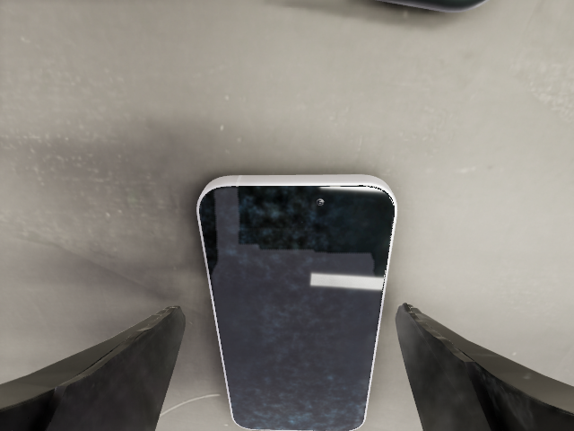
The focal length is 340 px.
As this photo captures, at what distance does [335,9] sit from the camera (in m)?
0.101

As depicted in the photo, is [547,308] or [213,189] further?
[547,308]

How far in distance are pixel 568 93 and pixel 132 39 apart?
0.462 ft

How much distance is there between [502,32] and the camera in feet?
0.337

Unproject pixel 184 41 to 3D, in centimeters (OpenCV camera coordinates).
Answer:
(-3.2, -5.4, 10.5)

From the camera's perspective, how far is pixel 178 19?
102mm

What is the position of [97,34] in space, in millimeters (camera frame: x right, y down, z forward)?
(-59, -56, 105)

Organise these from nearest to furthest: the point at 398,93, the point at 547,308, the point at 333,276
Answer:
the point at 398,93, the point at 333,276, the point at 547,308

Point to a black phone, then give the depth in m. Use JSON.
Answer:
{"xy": [266, 254], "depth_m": 0.128}

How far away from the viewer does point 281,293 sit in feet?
0.449

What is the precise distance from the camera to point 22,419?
64 mm

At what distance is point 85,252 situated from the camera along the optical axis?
0.467 ft

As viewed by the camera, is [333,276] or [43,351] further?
[43,351]

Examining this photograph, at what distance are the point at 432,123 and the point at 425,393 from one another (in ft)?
0.296

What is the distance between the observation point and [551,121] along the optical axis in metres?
0.115

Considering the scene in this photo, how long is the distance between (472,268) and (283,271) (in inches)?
3.17

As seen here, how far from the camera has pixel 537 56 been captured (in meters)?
0.105

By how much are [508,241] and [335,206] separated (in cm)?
7.7
